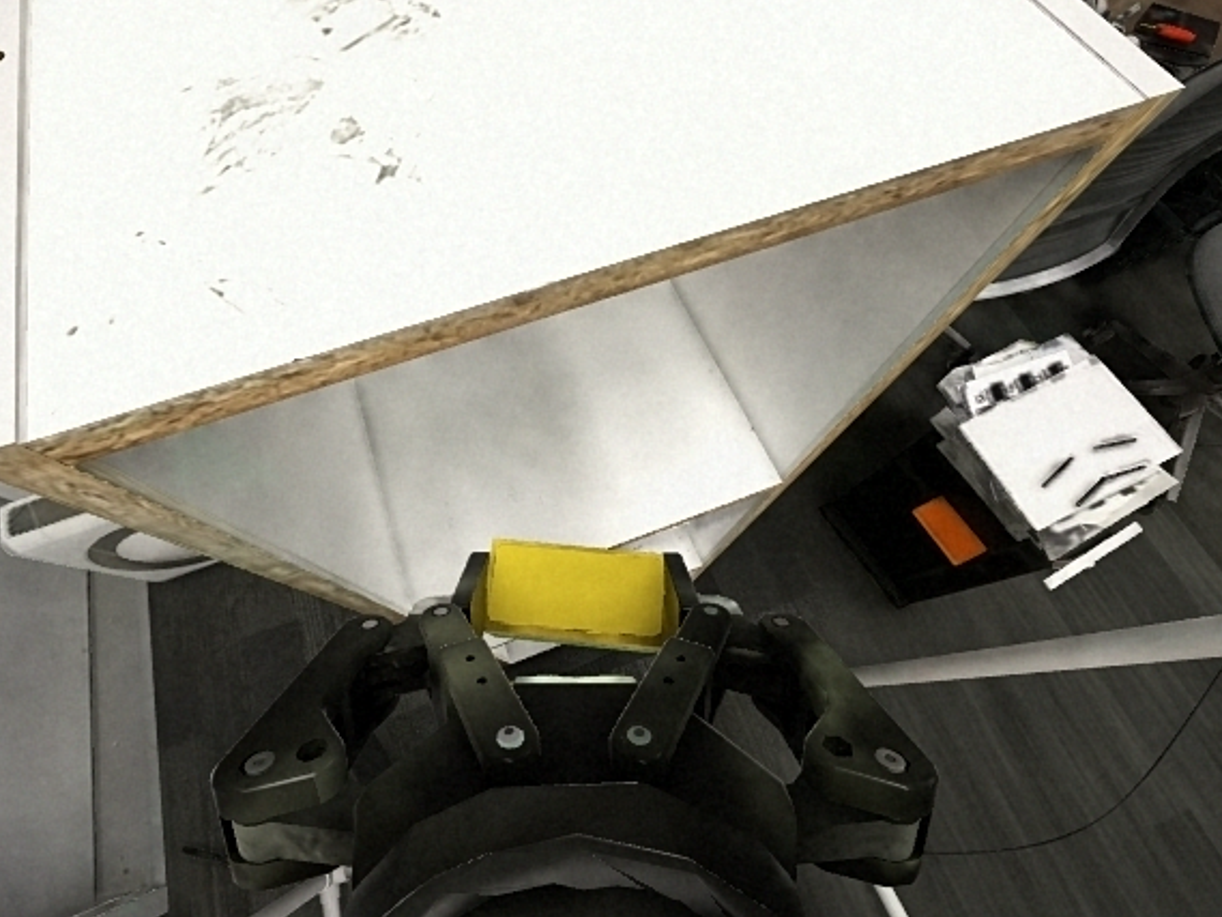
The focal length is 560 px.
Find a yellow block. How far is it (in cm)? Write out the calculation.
Location: (602, 578)
Endpoints: (487, 586), (665, 602)
Span in the image = sqrt((665 - 487)^2 + (602 - 586)^2) = 179 px
True span ≈ 6.0 cm
Distance = focal length * true span / span in the image = 560 * 6.0 / 179 = 18.8 cm
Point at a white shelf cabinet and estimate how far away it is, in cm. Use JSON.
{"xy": [351, 78], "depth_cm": 15.9}
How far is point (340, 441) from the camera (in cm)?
35.8
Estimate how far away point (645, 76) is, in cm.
15.9
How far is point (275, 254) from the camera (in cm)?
13.4
